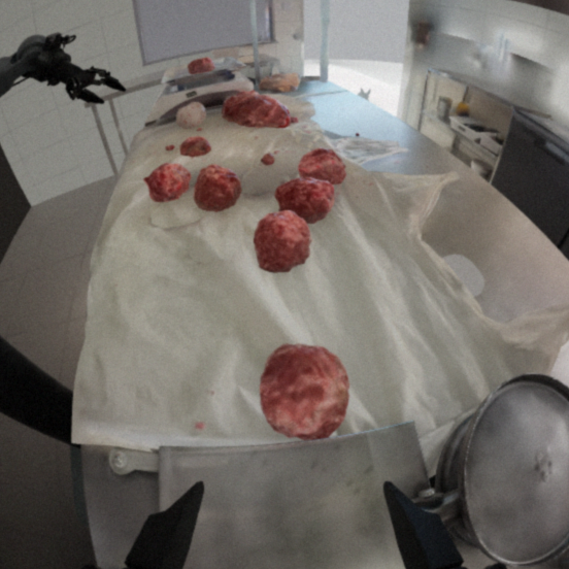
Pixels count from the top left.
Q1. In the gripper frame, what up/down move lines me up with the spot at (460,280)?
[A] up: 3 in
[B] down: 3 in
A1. A

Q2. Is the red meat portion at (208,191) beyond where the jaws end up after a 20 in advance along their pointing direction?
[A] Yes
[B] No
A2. B

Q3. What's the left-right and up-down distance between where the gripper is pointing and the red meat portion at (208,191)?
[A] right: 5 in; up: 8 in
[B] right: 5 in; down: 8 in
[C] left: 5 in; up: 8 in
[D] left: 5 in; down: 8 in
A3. C

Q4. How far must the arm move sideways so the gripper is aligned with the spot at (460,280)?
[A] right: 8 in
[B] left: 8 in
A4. A

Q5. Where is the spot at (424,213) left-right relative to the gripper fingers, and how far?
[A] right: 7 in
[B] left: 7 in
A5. A

